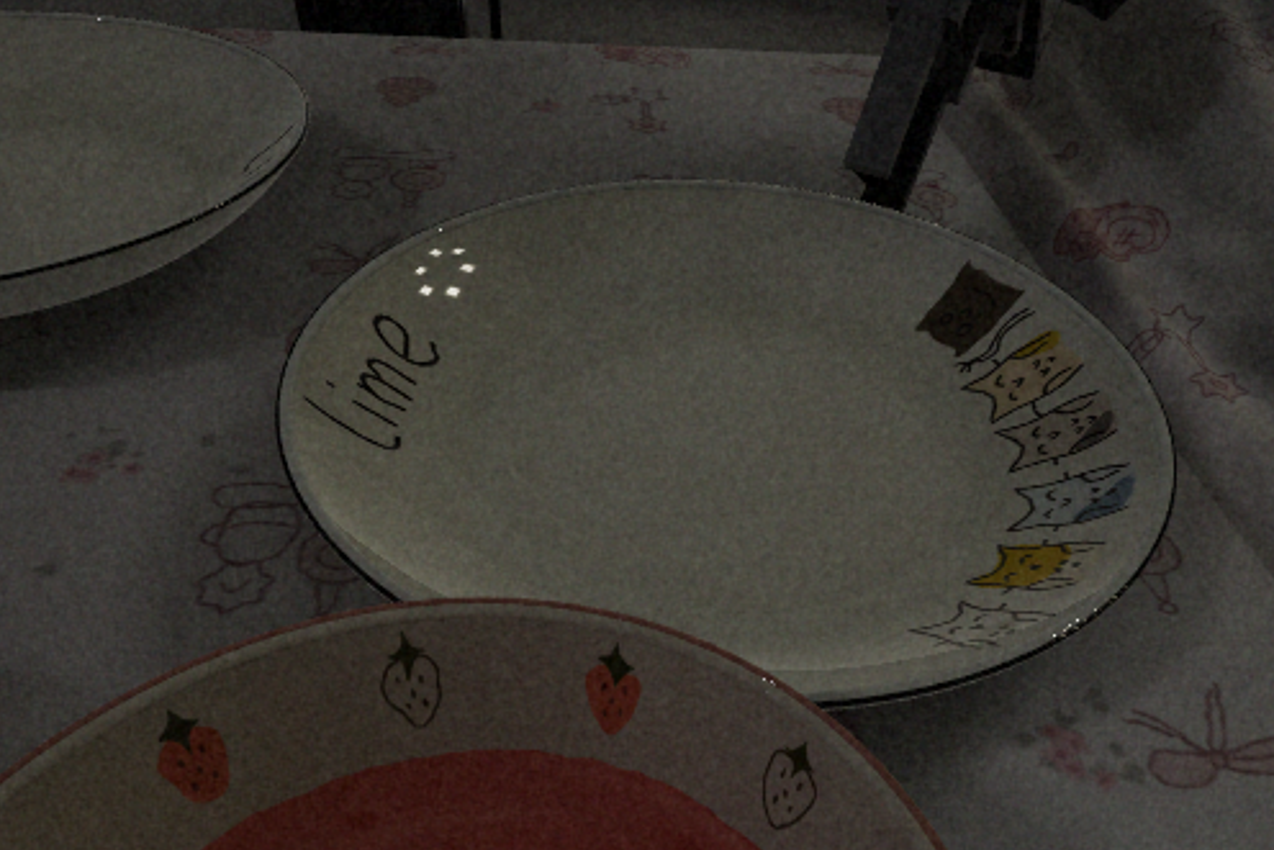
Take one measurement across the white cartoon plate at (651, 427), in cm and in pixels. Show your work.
Actual size ≈ 20.1 cm
Edges: (306, 321), (1163, 535)
Size in pixels = √((1163 − 306)² + (535 − 321)²) = 883 px
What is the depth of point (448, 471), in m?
0.24
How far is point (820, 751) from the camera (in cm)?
13.7
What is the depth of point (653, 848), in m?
0.16
